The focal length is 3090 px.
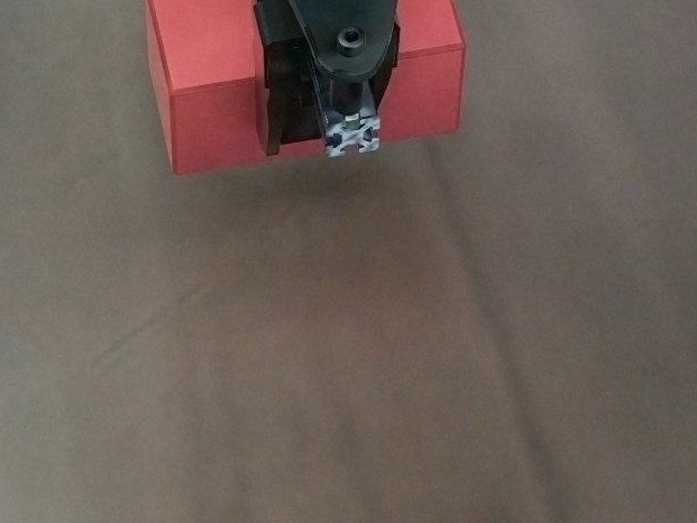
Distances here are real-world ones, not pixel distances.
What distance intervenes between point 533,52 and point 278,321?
8.9 cm

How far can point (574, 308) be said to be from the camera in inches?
25.71

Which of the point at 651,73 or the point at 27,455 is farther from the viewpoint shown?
the point at 651,73

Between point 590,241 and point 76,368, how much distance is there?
11.3cm

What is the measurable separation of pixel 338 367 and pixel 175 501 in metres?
0.04

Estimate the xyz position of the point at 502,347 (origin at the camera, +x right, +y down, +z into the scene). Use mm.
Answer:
(32, 18, 648)

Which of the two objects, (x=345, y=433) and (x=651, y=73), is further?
(x=651, y=73)

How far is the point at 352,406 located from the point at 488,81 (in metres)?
0.09

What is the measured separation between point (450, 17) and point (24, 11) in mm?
118

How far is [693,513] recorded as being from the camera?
627mm

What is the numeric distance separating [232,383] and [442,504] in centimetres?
5.2

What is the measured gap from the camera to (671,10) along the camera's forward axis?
693mm

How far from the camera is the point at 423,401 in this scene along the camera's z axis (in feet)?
2.11

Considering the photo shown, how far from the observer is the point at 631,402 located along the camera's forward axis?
0.64 m

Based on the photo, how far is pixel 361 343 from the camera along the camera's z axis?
2.130 feet

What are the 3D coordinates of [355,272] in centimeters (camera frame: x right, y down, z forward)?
(0.1, 0.2, 65.8)

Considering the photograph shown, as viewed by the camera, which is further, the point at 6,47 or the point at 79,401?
the point at 6,47

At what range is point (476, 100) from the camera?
0.68m

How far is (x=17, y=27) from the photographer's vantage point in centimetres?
69.3

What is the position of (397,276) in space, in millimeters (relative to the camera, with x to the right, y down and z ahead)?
(11, 3, 658)

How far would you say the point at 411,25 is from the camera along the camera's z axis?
2.043 ft
